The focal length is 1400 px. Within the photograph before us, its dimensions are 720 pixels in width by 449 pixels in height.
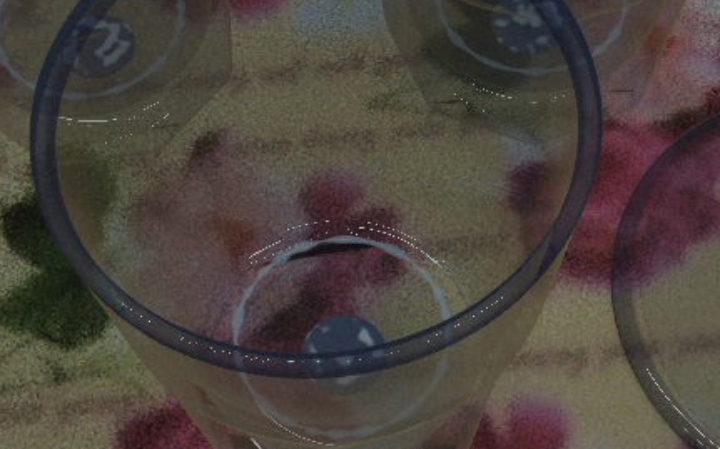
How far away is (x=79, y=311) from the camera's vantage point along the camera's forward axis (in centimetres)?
22.5

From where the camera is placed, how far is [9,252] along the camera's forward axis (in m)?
0.230

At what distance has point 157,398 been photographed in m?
0.217

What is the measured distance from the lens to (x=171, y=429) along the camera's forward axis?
214 mm

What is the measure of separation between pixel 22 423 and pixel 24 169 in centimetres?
4.6

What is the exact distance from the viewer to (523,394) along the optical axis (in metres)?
0.215

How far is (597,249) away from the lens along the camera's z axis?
0.742 ft

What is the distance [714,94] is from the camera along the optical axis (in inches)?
9.45

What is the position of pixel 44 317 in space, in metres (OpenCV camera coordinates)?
(-0.050, 0.015, 0.224)

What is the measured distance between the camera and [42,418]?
8.51 inches

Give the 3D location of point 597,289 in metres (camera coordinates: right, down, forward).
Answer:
(0.038, 0.010, 0.223)

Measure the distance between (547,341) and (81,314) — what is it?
0.074m
